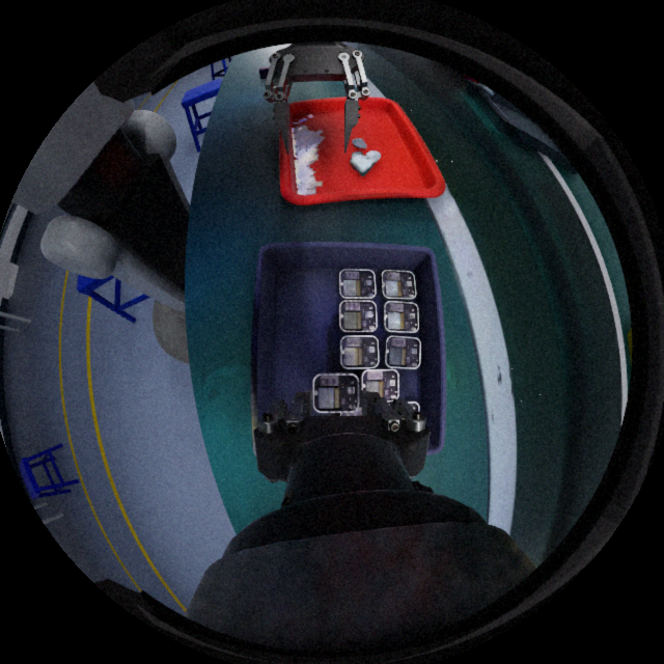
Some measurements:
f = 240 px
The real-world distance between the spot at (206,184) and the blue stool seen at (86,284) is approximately 82 cm.
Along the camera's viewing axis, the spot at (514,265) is 31 cm out.
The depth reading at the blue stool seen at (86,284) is 59 cm.
